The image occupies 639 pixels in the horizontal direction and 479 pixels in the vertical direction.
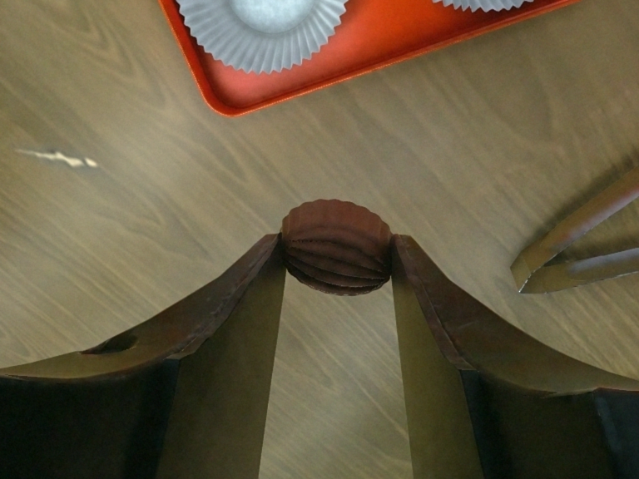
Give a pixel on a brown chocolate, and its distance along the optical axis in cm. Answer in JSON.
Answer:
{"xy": [332, 259], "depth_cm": 13.8}

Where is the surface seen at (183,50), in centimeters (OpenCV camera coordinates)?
(-6.6, -9.1, 22.9)

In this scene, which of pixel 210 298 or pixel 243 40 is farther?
pixel 243 40

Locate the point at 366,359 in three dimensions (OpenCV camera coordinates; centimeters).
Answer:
(3.4, 8.6, 34.0)

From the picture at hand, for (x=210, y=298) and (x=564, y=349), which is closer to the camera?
(x=210, y=298)

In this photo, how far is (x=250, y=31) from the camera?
0.235 metres

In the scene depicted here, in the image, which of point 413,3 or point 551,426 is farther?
point 413,3

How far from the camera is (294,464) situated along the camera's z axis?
408mm

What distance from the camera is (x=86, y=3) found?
0.239 m

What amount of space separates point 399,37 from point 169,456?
0.720ft

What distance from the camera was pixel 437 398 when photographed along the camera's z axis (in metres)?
0.078

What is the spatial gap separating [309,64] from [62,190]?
0.173 m

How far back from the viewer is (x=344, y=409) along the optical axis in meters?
0.368

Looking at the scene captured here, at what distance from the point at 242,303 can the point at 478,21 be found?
7.67 inches

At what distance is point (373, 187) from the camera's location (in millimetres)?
274

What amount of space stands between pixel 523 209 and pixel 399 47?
0.116 metres

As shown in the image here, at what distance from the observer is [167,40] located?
0.244m

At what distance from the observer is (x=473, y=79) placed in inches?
9.43
